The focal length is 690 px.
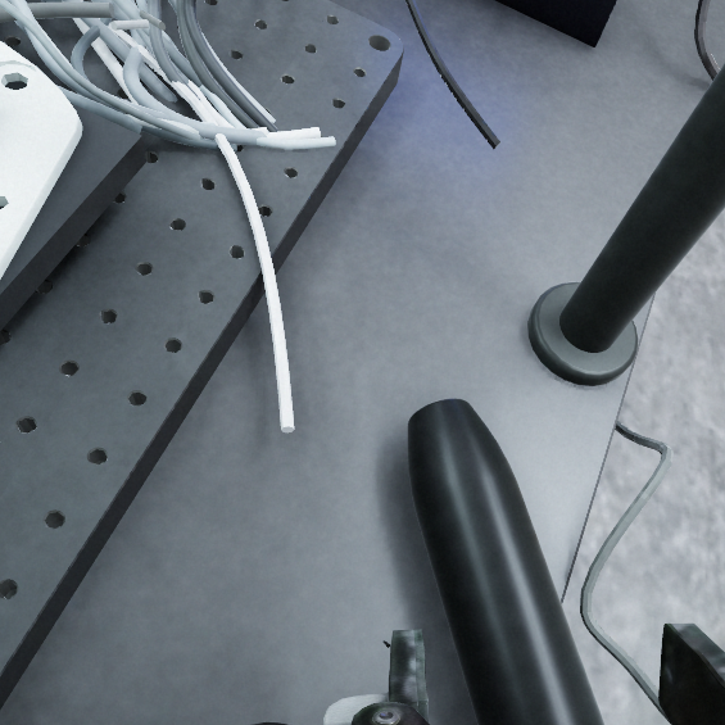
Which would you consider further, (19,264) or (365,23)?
(365,23)

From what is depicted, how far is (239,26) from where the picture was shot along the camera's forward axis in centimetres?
37.1

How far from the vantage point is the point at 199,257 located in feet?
0.96

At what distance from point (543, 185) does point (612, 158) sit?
0.167 feet

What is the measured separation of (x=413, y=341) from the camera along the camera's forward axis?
307mm

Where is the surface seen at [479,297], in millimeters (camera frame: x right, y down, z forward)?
(55, -26, 326)

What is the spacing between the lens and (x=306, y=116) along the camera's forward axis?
34.6cm

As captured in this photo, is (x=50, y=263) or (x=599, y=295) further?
(x=599, y=295)

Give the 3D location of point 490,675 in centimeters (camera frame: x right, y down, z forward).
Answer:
(4.1, 9.9, 20.0)

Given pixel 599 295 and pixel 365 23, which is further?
pixel 365 23

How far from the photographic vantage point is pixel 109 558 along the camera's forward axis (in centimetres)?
23.8

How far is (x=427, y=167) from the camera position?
36.5 cm

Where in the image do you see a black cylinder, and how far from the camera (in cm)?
(499, 584), 21.1 cm

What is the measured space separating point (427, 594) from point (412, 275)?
0.484 feet

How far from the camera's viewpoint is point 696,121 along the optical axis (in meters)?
0.22

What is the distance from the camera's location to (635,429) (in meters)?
1.28

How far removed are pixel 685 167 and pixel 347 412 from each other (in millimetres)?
146

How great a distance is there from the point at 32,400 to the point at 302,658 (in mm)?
127
